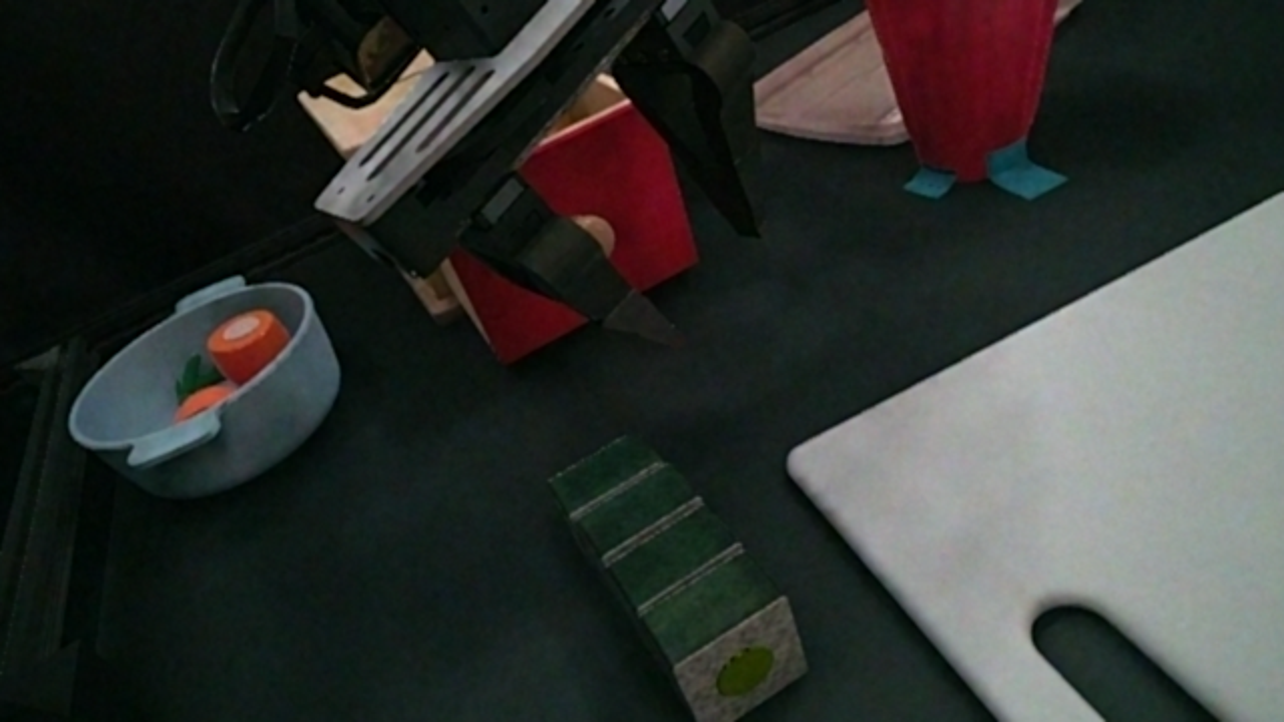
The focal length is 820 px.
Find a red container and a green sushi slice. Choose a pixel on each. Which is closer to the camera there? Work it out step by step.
Red container: at (986, 47), depth ≈ 36.2 cm
Green sushi slice: at (661, 506), depth ≈ 25.5 cm
Compare the depths: 25.5 < 36.2
Closer: green sushi slice
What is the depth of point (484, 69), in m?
0.227
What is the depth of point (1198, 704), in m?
0.205
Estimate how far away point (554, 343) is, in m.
0.411
